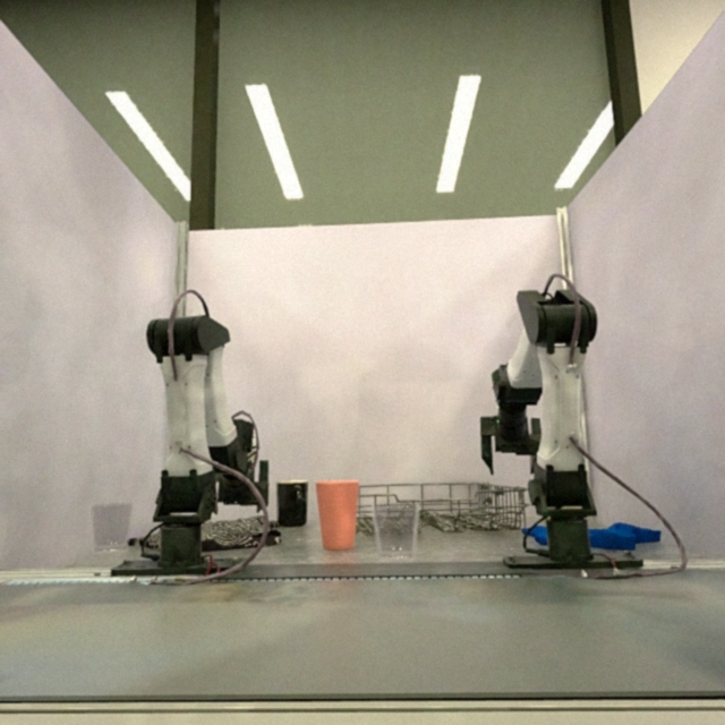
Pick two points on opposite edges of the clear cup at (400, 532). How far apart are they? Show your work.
Physical size ≈ 7.7 cm
Edge pixels: (373, 532), (418, 532)
Apparent size = 418 − 373 = 45 px
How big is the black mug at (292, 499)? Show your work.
Physical size ≈ 12.1 cm
Edge pixels: (292, 480), (292, 527)
Apparent size = 527 − 480 = 47 px
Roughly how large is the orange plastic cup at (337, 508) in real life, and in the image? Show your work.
Physical size ≈ 13.4 cm
Edge pixels: (337, 480), (337, 550)
Apparent size = 550 − 480 = 70 px
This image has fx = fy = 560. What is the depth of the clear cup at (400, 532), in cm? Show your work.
Distance = focal length × physical size ÷ apparent size = 560 × 7.7 ÷ 45 = 95.8 cm
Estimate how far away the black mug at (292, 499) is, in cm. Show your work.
Distance = focal length × physical size ÷ apparent size = 560 × 12.1 ÷ 47 = 144.2 cm
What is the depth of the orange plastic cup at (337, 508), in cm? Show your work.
Distance = focal length × physical size ÷ apparent size = 560 × 13.4 ÷ 70 = 107.2 cm
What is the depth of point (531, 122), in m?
2.03
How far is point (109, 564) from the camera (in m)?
1.00
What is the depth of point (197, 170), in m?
1.97
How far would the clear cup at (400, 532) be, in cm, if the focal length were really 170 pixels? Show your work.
Distance = focal length × physical size ÷ apparent size = 170 × 7.7 ÷ 45 = 29.1 cm
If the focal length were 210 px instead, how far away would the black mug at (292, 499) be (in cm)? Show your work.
Distance = focal length × physical size ÷ apparent size = 210 × 12.1 ÷ 47 = 54.1 cm
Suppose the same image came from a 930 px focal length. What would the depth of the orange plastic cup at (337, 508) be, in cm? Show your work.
Distance = focal length × physical size ÷ apparent size = 930 × 13.4 ÷ 70 = 178.0 cm
